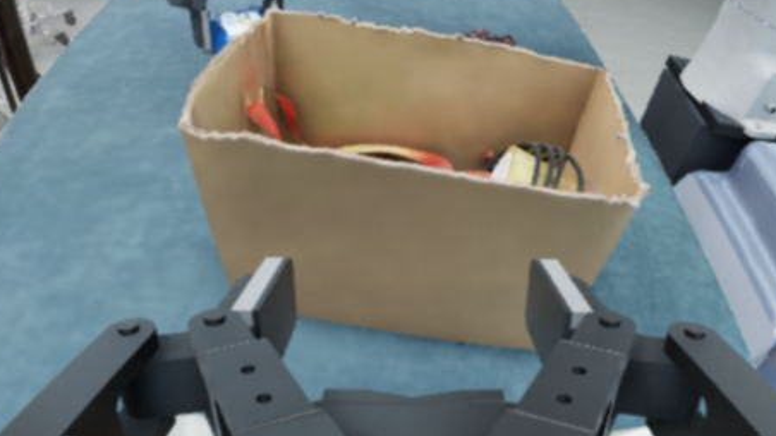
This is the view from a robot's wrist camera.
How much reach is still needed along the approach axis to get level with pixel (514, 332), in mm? Roughly 172 mm.
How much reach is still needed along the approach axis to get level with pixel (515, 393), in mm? Roughly 152 mm.
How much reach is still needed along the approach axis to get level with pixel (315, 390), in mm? Roughly 140 mm.
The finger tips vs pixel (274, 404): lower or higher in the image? Higher.
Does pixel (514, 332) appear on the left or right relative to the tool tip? Right.
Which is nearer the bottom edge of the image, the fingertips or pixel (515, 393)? Pixel (515, 393).
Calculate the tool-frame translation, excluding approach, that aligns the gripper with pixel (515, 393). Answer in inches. Right by 2.7 in / down by 5.7 in.
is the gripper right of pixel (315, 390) Yes.
